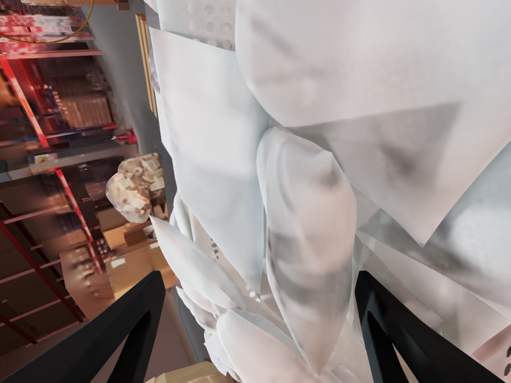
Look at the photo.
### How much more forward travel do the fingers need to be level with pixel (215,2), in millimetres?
164 mm in the pointing direction.

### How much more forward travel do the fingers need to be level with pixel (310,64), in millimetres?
15 mm in the pointing direction.

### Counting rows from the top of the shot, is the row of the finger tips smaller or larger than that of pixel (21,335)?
The row number is smaller for the finger tips.

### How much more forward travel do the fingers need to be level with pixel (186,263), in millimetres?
80 mm in the pointing direction.

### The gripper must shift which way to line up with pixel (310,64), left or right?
Right for pixel (310,64).

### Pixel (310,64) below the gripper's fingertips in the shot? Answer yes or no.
No.

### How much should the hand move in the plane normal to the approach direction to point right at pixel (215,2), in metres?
The in-plane displacement from the gripper axis to pixel (215,2) amounts to 0.036 m to the left and 0.109 m up.

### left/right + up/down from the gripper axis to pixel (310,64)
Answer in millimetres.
The sideways and vertical offset from the gripper's axis to pixel (310,64) is 17 mm to the right and 84 mm up.

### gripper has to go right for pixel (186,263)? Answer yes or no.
no

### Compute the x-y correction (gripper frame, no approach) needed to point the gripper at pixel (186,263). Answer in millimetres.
It's 64 mm to the left and 76 mm down in the gripper's frame.

